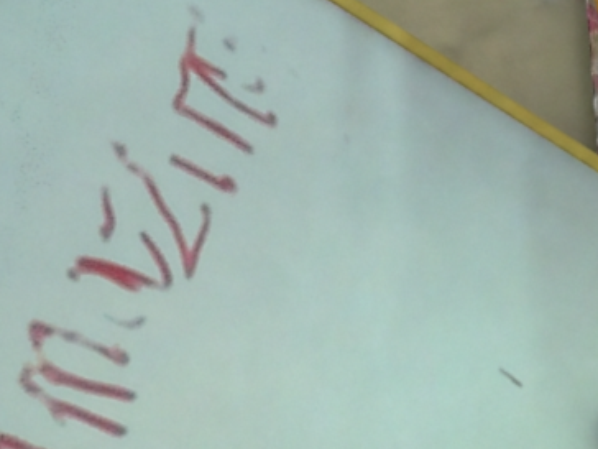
Q1. Tell me the distance from the camera to the spot at x=324, y=45. Use cm.
A1. 38.2 cm

Q2. Tell me the distance from the camera to the spot at x=501, y=329. Use cm.
A2. 38.4 cm

Q3. Tell me the distance from the camera to the spot at x=569, y=306. Use cm.
A3. 40.1 cm

Q4. Tell me the distance from the camera to the spot at x=22, y=364. Use cm.
A4. 31.0 cm

Q5. Tell me the distance from the camera to the spot at x=355, y=86. Use cm.
A5. 38.3 cm

